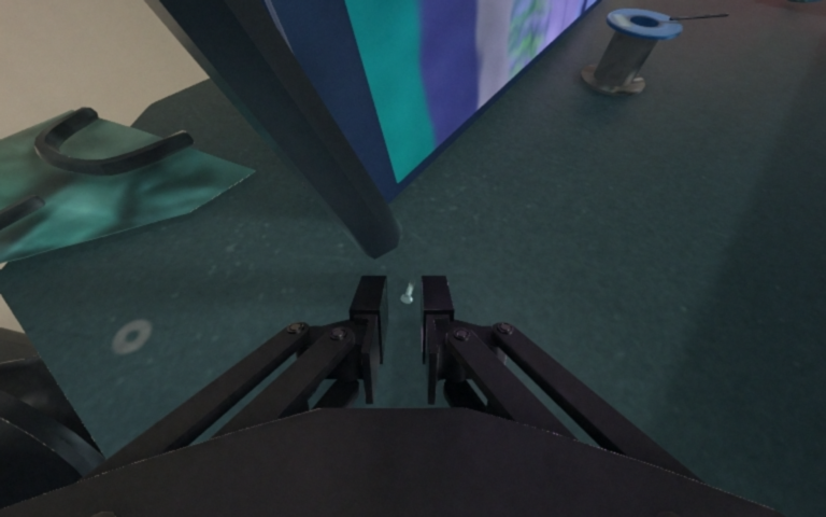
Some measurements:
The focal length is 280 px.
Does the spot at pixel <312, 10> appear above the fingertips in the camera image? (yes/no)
Yes.
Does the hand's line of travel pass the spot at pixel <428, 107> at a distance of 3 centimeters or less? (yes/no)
No
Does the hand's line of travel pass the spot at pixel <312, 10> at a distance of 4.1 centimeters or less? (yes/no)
No
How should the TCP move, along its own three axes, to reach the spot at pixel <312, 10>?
Move 2.7 centimeters left, 8.4 centimeters up and 2.5 centimeters forward.
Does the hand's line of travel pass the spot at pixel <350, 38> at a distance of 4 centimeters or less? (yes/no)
No
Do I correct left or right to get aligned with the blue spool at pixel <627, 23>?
For the blue spool, it's right.
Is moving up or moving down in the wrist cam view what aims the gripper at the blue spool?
Up.
